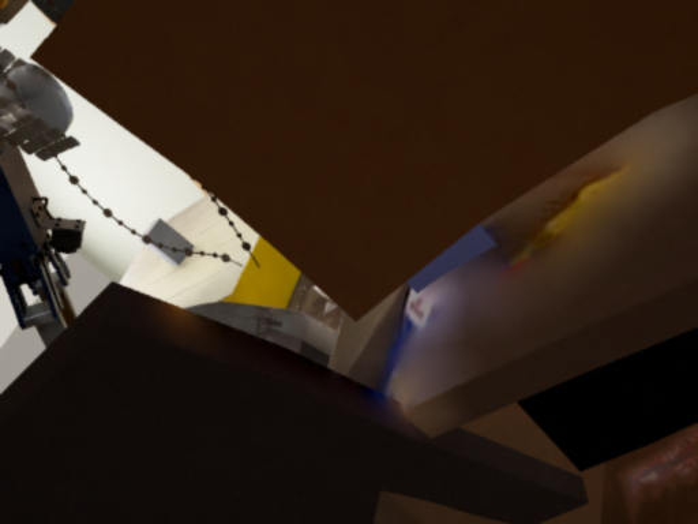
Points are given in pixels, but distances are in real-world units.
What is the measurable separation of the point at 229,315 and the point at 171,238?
43.3cm

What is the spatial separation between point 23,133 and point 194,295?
0.969ft

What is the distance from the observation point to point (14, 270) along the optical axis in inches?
23.63

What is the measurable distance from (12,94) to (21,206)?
189 mm

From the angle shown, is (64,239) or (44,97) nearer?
(44,97)

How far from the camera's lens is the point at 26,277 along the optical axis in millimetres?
619

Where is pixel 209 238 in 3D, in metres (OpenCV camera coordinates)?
(-0.147, -0.025, 0.784)

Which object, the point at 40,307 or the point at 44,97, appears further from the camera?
the point at 40,307

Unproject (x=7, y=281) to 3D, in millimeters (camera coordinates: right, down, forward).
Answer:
(-276, 16, 601)

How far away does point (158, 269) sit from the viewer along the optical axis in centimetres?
83.3

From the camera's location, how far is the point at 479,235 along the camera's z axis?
9.21 inches

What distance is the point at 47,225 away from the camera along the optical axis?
2.039 feet

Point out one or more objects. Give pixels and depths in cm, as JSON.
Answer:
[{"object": "bead string", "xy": [75, 182], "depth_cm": 43.6}]

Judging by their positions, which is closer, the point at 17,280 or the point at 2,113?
the point at 2,113

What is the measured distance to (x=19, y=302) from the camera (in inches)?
24.46

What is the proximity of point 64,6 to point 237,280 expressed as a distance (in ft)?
2.250

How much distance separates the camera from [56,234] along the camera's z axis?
62.4 cm

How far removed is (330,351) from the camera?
0.371 m
